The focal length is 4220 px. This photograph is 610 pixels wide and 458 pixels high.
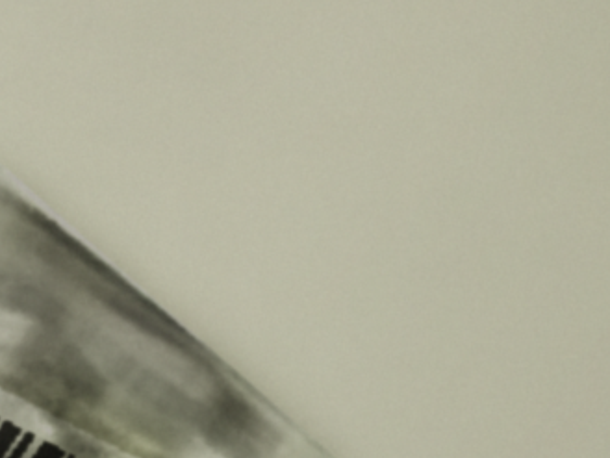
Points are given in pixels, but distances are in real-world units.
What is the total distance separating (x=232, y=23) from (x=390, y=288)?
7.8cm

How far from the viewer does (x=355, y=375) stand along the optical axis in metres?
1.048

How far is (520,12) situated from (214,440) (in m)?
0.134

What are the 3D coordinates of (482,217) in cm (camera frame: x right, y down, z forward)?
(4.4, -0.3, 105.5)

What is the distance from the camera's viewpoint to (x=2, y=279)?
3.422ft

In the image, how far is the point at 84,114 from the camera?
105.7 cm

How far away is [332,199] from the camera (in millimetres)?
1055

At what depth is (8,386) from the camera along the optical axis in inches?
40.83

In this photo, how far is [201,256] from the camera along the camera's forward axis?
1052 mm

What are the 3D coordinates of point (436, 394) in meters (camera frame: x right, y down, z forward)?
(0.033, 0.041, 1.047)

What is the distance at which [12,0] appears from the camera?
106.2 centimetres

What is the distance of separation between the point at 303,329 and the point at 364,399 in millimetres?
23

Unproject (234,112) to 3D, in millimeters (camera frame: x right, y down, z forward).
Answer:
(-18, -29, 1058)

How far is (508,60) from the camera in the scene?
1.063 m

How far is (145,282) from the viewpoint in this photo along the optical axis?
41.34 inches
